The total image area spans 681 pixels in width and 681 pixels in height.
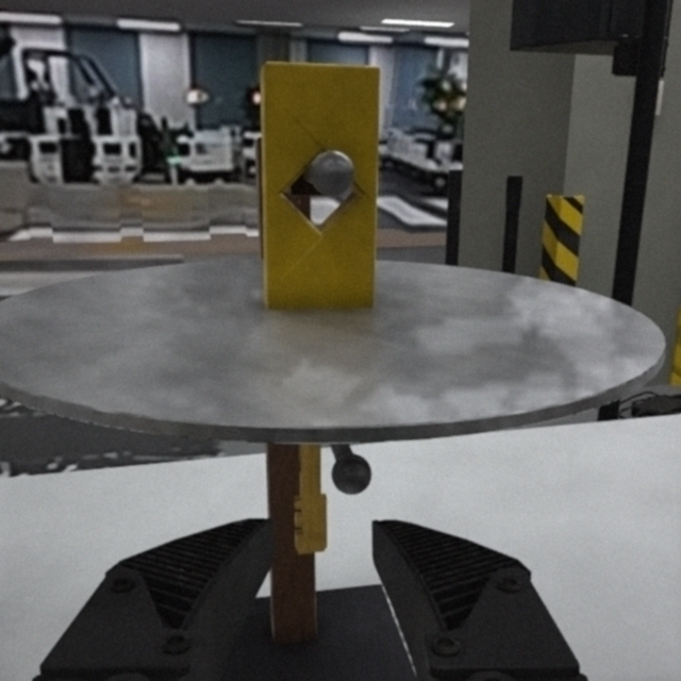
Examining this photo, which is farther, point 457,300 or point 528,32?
point 528,32

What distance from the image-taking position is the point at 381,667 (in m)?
0.32

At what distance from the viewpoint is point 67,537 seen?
46.4cm

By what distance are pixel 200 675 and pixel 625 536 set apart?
0.41 meters

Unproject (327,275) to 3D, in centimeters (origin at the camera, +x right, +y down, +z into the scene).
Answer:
(-0.4, -1.8, 17.8)

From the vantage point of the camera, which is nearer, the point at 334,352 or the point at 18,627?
the point at 334,352

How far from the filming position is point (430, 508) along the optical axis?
0.50 m

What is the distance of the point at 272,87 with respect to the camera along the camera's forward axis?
164 mm

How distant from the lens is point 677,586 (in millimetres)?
411

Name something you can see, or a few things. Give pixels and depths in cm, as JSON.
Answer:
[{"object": "key", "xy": [313, 502], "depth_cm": 22.5}, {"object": "large grey disc", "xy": [278, 334], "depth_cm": 15.4}]

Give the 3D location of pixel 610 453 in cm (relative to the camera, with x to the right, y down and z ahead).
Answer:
(24.5, 10.3, 59.5)

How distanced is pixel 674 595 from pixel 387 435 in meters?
0.39

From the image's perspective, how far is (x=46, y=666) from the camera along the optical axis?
0.344ft

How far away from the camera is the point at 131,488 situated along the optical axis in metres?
0.53

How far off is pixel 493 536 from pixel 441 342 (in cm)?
35.6

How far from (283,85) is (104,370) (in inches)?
3.35

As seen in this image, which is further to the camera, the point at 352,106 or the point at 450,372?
the point at 352,106

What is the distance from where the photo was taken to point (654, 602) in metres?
0.40
